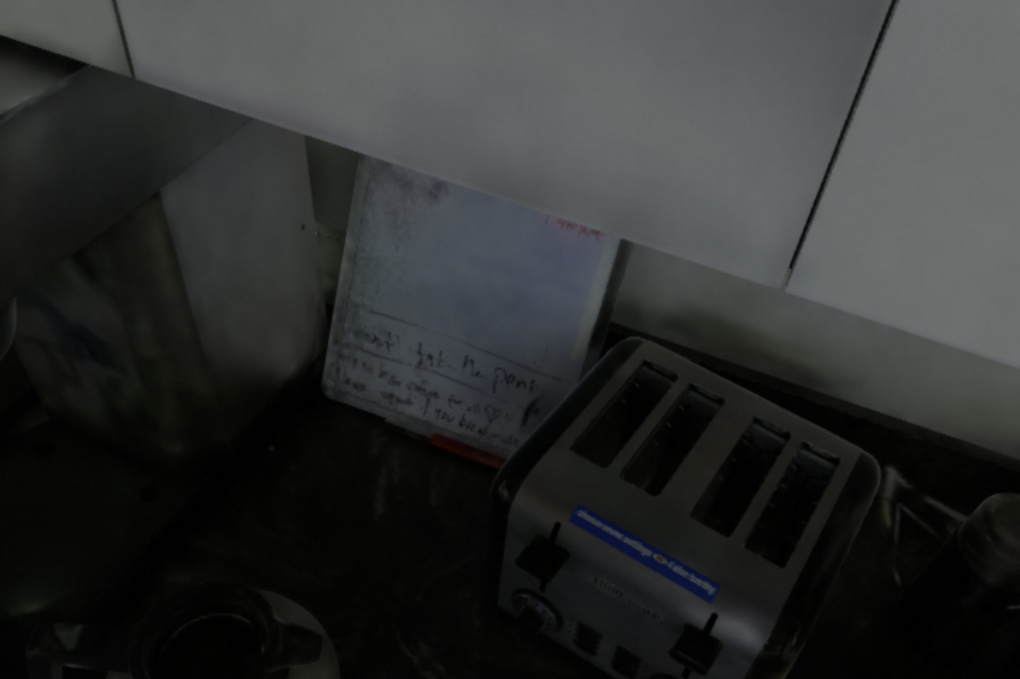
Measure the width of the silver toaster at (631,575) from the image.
Roughly 0.270m
